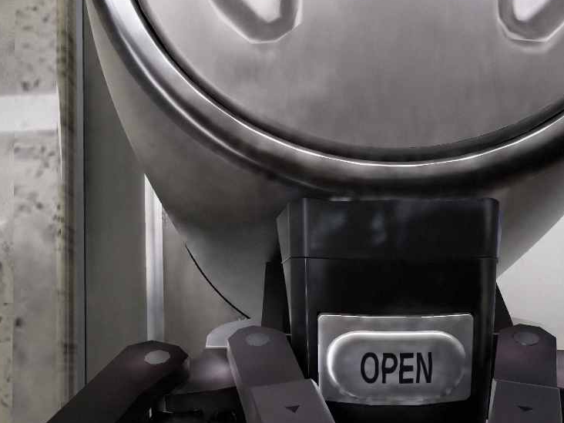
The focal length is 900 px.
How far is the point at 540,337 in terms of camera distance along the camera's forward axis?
0.571 feet

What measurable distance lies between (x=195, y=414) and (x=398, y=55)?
77 millimetres

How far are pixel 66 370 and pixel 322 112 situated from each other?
19.7 cm

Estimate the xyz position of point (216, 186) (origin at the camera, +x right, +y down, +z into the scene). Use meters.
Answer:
(-0.013, -0.005, 0.183)

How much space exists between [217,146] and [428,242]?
4.3 cm

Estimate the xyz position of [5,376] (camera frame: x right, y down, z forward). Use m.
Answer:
(-0.098, 0.059, 0.323)

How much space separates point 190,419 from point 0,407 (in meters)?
0.173

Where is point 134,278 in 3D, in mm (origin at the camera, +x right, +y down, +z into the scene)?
(-72, 33, 441)

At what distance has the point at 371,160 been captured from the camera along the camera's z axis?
6.57 inches

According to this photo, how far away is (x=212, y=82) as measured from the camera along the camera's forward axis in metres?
0.167

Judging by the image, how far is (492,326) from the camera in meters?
0.173

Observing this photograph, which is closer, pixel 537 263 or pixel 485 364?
pixel 485 364

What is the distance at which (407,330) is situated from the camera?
16.6 centimetres

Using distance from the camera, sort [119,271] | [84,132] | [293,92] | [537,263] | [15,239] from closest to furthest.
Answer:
1. [293,92]
2. [15,239]
3. [84,132]
4. [119,271]
5. [537,263]

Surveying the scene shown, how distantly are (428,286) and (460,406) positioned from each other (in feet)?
0.084

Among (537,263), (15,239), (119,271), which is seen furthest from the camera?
(537,263)

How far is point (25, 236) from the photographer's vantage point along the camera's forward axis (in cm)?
33.1

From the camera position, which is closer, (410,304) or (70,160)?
(410,304)

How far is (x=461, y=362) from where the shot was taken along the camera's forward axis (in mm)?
168

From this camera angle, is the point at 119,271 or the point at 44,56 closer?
the point at 44,56

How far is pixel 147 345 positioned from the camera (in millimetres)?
174

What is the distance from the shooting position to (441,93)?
16.2cm
